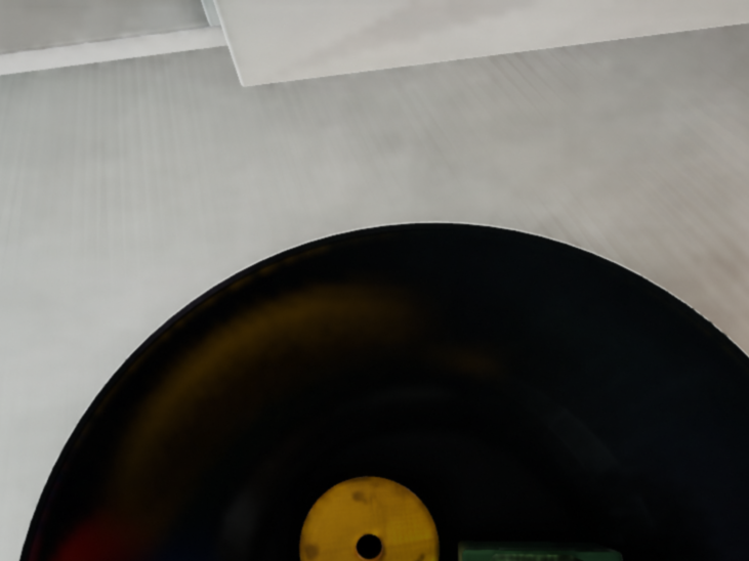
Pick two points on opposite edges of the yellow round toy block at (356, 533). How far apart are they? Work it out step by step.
True size ≈ 3.5 cm
Opposite edges: (301, 533), (437, 533)
Apparent size = 437 - 301 = 136 px
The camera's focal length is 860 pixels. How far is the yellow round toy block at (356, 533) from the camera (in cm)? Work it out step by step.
Depth = focal length * true size / apparent size = 860 * 3.5 / 136 = 22.1 cm
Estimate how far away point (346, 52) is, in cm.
18.4
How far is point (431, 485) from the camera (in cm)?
23.5
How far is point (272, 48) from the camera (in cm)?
17.8
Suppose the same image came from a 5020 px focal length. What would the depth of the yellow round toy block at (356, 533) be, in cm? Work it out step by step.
Depth = focal length * true size / apparent size = 5020 * 3.5 / 136 = 129.2 cm
